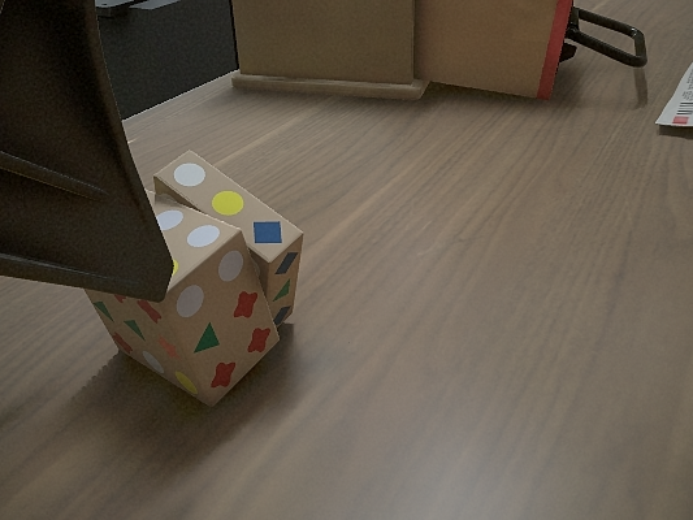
Which one is deeper in the image, the wooden drawer at [492, 55] or point [50, 3]?
the wooden drawer at [492, 55]

As seen in the photo, which lies farther from the camera: point [102, 156] or point [661, 221]?
point [661, 221]

Which sits closer to the camera, point [206, 100] or point [479, 281], in this frame?
point [479, 281]

I want to know how far point [128, 20] is from the wooden drawer at [492, 55]. [cm]
50.1 cm

How far does point [115, 220] sit from point [102, 156]? [cm]
1.7 cm

From the camera, how far is point [128, 20]? [cm]
83.5 cm

Where along the depth axis is point [115, 220], counting from the camera? [cm]
18.9 cm

